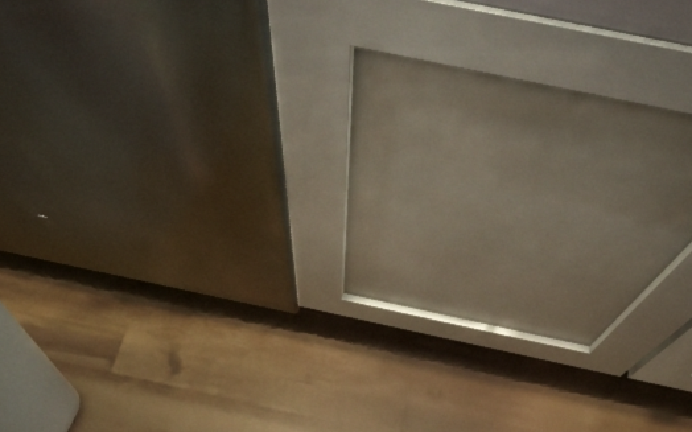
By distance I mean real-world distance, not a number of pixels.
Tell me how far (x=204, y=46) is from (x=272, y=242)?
312 mm

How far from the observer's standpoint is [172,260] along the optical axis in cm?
94.8

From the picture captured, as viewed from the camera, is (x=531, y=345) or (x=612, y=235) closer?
(x=612, y=235)

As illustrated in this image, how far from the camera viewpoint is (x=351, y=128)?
623mm

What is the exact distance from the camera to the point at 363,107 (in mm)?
593

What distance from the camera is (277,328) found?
1105 mm

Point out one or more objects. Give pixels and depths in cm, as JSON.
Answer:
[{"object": "cabinet doors", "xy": [450, 188], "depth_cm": 66.8}]

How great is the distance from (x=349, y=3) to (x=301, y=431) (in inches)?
27.57

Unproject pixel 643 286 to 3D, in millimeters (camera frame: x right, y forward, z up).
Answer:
(293, 747, -69)

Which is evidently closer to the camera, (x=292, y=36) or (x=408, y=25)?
(x=408, y=25)

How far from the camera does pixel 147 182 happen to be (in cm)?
77.7

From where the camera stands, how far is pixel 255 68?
571 millimetres

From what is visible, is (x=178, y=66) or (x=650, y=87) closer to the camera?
(x=650, y=87)

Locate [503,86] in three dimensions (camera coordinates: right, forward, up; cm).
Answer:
(11.0, 53.3, 9.0)

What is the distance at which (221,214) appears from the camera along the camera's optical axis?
803 millimetres

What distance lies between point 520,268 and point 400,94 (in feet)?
0.939

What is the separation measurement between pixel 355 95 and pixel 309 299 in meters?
0.430

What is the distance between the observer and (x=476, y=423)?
1.046 m
